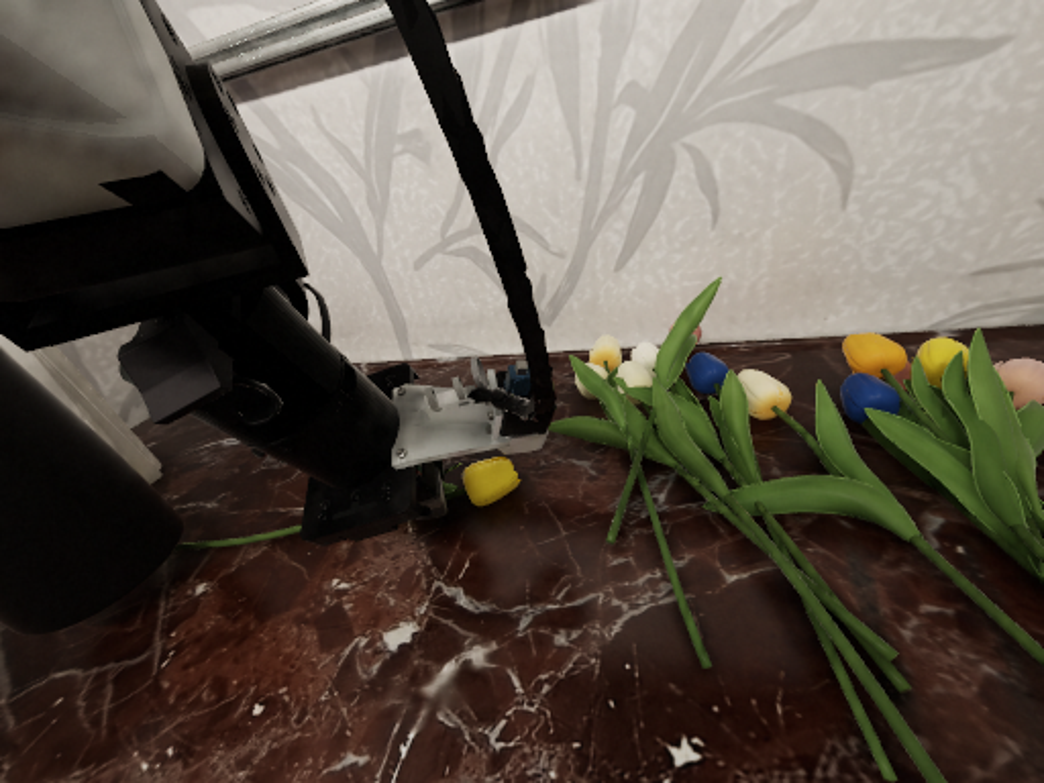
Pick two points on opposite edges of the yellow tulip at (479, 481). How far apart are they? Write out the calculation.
Real size ≈ 3.3 cm
Opposite edges: (471, 465), (490, 503)
Size in the image = √((490 - 471)² + (503 - 465)²) = 42 px
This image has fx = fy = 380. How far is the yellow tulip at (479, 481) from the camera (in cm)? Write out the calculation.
Depth = focal length · real size / size in the image = 380 · 3.3 / 42 = 29.9 cm
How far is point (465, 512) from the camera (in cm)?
30.2
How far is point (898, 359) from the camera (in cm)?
30.3
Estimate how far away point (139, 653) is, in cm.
24.9
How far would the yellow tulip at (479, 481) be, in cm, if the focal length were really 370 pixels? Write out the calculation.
Depth = focal length · real size / size in the image = 370 · 3.3 / 42 = 29.1 cm
